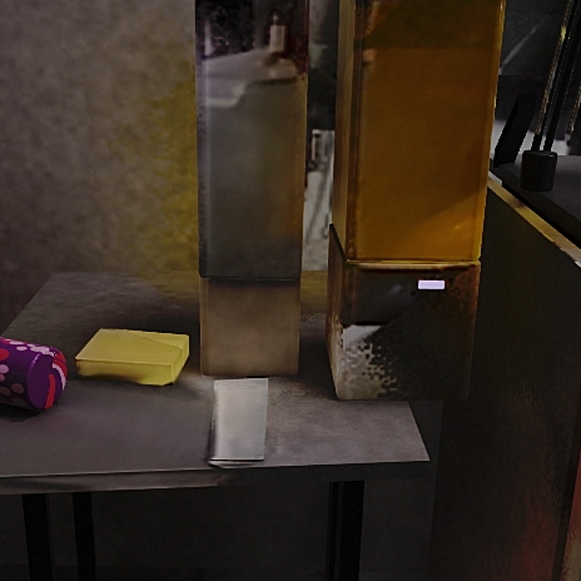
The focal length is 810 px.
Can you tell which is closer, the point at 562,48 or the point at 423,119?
the point at 423,119

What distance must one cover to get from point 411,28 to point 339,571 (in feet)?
2.523

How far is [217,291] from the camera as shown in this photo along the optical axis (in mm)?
873

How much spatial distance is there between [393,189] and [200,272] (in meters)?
0.221

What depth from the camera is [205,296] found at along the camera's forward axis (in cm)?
87.6

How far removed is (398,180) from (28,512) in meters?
0.672

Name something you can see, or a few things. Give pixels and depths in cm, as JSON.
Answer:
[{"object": "tall yellow box", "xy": [387, 204], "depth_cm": 79.0}, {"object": "yellow sponge", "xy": [117, 351], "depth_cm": 90.5}, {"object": "light grey rectangle", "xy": [231, 438], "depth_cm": 76.3}, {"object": "tall narrow box", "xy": [244, 25], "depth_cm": 77.8}]

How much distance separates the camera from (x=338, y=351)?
845mm

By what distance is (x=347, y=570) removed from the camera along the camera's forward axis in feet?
3.804

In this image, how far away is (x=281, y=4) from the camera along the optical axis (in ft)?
2.536

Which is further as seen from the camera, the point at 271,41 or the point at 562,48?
the point at 562,48

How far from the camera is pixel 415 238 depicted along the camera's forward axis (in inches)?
31.56

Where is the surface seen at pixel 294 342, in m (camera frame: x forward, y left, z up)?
(0.897, -0.005, -0.058)

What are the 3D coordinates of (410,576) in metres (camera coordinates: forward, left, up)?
(1.496, -0.223, -0.535)

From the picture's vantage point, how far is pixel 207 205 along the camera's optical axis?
0.830 metres

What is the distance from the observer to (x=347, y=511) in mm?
1128

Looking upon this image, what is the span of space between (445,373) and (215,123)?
0.348m
